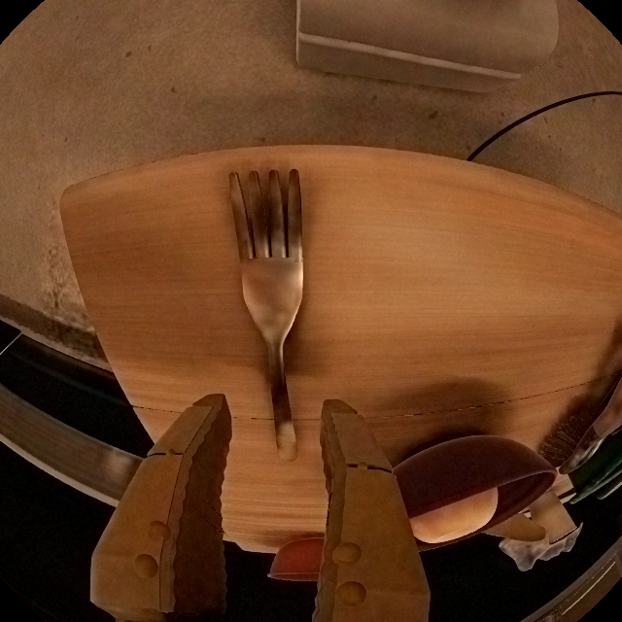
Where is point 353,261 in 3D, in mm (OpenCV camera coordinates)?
(17, -20, 110)

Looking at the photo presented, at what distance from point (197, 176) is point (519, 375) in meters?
0.21

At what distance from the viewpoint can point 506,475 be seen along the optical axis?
0.332 ft

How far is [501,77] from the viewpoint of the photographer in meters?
0.26

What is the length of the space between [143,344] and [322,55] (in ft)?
1.49

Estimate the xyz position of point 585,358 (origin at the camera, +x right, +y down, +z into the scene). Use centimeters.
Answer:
(21.6, 3.7, 14.5)

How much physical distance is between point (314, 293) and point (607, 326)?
22.7 centimetres

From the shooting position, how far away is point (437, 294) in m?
0.12

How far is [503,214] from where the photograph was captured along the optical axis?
3.84 inches

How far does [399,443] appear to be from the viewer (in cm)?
17.7

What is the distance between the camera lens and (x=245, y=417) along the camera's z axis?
0.16 metres

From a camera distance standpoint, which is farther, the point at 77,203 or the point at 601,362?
the point at 601,362

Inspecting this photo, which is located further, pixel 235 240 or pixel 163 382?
pixel 163 382

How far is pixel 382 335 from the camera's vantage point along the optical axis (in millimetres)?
129

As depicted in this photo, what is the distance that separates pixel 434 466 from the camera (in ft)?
0.43

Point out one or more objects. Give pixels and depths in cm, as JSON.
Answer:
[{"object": "fork", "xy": [279, 286], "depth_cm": 11.2}, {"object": "dark handled brush", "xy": [580, 451], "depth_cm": 14.9}]

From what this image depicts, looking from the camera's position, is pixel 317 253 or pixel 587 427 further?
pixel 587 427

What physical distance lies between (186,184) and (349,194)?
6.2cm
